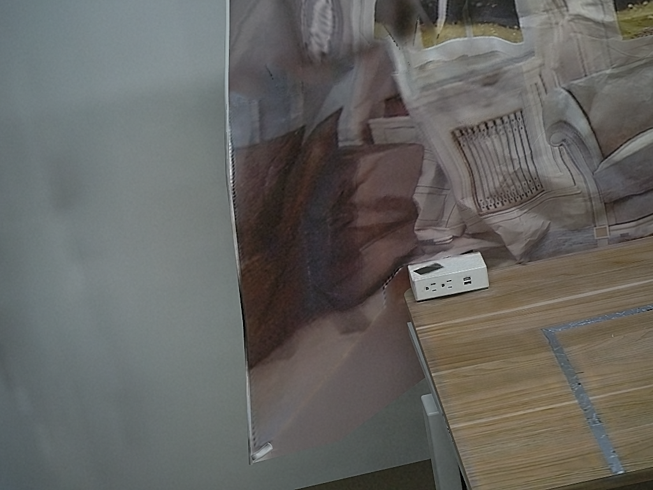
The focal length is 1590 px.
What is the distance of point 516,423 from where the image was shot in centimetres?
254.1

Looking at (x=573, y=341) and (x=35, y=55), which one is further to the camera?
(x=35, y=55)

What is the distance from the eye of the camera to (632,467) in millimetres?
2378

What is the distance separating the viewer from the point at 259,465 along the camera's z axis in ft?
13.106

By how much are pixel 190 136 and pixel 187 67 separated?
165 mm

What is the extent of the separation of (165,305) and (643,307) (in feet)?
4.491

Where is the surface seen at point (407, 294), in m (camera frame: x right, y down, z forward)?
(0.153, 0.094, 3.003)

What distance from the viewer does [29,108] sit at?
11.716ft

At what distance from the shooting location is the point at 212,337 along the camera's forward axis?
3.845 meters

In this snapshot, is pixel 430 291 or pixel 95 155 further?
pixel 95 155

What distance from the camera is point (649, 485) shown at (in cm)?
379.3

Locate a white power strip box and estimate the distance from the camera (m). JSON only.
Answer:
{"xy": [465, 279], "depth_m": 2.953}

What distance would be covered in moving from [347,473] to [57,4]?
1396 mm

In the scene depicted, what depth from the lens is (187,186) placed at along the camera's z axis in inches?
145.36

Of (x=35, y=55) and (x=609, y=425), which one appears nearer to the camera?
(x=609, y=425)

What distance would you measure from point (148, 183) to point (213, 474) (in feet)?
2.601

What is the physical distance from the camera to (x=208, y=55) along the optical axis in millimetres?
3582

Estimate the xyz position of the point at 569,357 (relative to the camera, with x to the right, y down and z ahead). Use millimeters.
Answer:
(413, 191, 2695)
